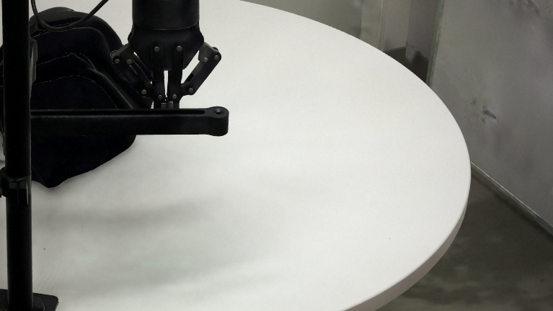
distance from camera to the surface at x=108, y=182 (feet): 8.7
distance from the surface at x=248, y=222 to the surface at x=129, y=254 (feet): 0.5
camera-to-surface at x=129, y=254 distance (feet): 8.3
